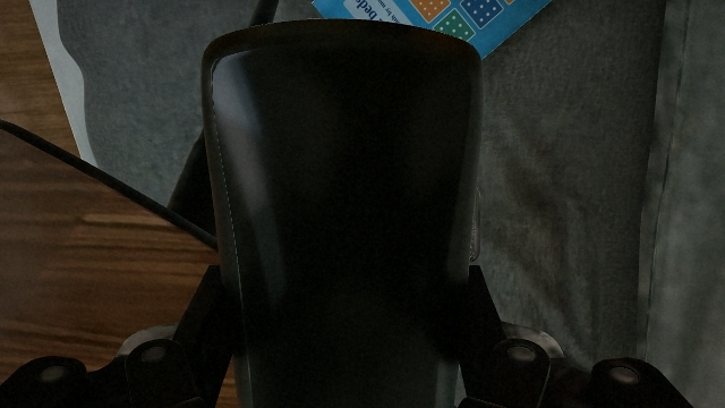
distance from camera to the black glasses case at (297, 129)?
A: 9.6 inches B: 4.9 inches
B
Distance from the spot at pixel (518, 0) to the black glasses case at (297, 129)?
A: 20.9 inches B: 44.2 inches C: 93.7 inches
A
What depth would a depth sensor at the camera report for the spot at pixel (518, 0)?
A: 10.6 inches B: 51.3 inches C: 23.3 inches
C
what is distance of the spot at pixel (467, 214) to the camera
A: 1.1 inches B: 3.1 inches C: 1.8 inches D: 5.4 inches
D
